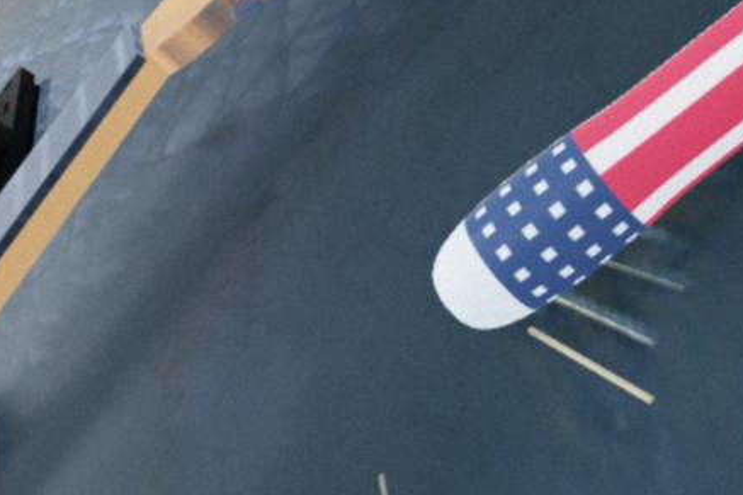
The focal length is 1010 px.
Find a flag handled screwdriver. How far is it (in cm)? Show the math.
Pixel: (580, 198)
Endpoints: (595, 115), (668, 207)
Size in the image = sqrt((668 - 595)^2 + (207 - 115)^2) = 117 px
Physical size ≈ 2.6 cm
Depth = focal length * physical size / size in the image = 1010 * 2.6 / 117 = 22.4 cm
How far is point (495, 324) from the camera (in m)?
0.231
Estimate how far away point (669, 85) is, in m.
0.212
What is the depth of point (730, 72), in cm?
20.6
